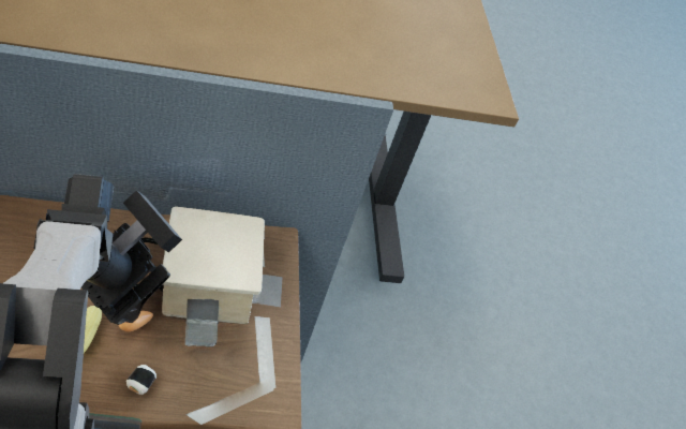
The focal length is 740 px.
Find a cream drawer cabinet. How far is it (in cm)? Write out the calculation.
Location: (219, 255)
Edges: (163, 260), (262, 270)
Apparent span = sqrt((262 - 163)^2 + (270 - 260)^2) = 100 px
True span ≈ 15.0 cm
Depth = focal length * true span / apparent span = 740 * 15.0 / 100 = 111.0 cm
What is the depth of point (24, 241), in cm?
120.5
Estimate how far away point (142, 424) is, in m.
1.051
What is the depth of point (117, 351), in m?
1.115
